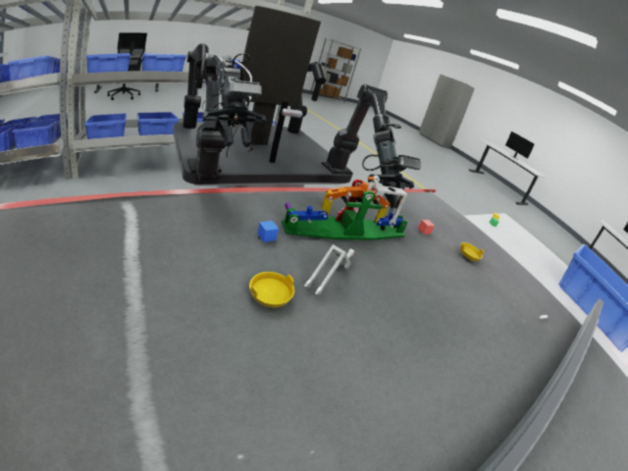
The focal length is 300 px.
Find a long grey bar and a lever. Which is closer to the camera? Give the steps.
Long grey bar: pixel (533, 427), depth ≈ 33.9 cm
Lever: pixel (303, 214), depth ≈ 76.7 cm
Comparison: 33.9 < 76.7
Answer: long grey bar
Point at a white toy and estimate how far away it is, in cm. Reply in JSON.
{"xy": [378, 188], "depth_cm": 79.0}
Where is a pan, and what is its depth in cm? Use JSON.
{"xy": [269, 291], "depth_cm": 57.4}
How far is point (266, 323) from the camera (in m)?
0.525
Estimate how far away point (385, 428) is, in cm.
39.9
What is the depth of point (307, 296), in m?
0.607
